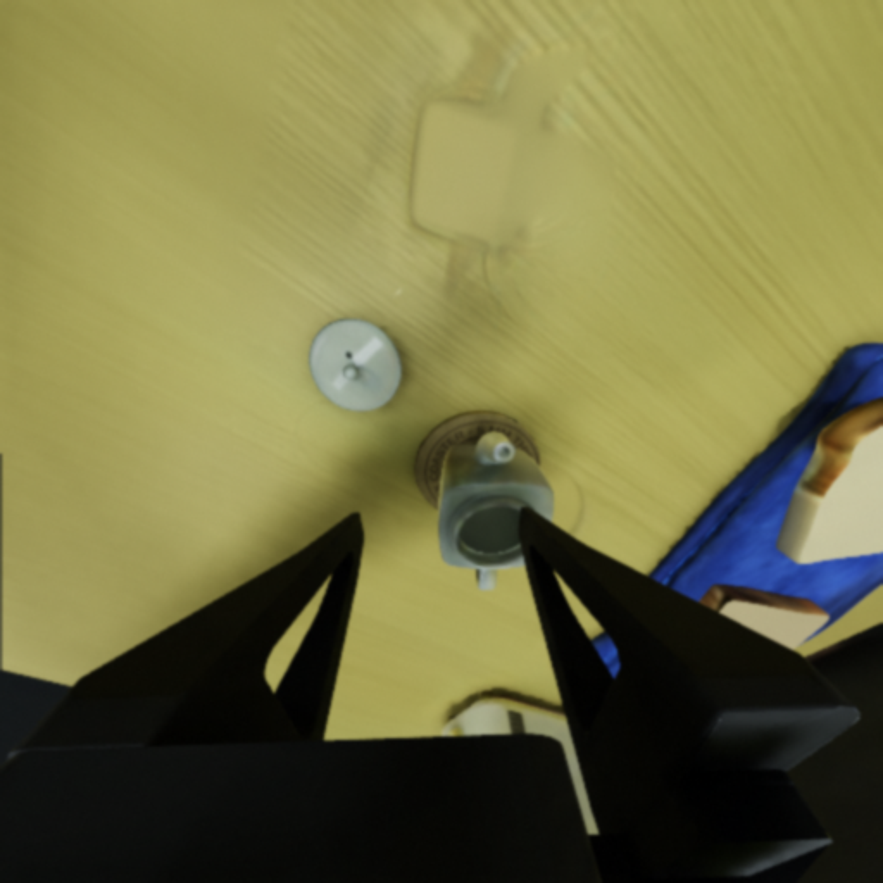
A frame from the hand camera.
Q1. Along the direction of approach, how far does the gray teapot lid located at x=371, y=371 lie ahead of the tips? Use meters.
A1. 0.08 m.

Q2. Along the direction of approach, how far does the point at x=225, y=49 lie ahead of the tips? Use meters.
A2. 0.10 m.

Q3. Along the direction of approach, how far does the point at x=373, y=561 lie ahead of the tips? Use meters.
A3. 0.09 m.

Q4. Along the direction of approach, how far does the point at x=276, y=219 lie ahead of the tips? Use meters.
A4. 0.10 m.

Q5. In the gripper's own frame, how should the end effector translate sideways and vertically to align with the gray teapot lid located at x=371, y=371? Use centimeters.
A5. Left 4 cm, up 4 cm.

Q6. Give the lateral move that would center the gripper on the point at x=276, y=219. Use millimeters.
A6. Left 84 mm.

